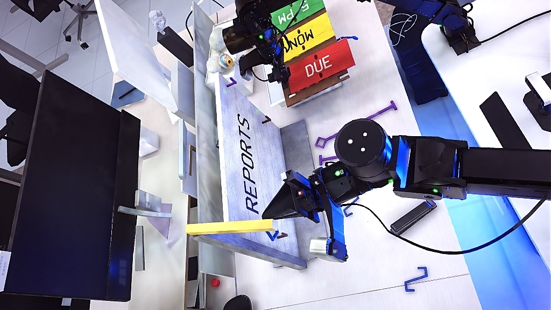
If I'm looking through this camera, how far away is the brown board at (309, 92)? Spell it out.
One hundred four centimetres.
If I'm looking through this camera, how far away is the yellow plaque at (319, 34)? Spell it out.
One hundred nine centimetres.
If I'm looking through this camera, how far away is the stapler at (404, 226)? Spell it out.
Eighty-seven centimetres.
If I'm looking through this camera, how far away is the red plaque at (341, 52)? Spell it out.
One hundred three centimetres.
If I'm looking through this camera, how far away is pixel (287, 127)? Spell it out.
One hundred seventeen centimetres.
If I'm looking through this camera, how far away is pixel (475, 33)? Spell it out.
One hundred centimetres.
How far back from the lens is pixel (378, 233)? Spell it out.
Ninety-three centimetres.
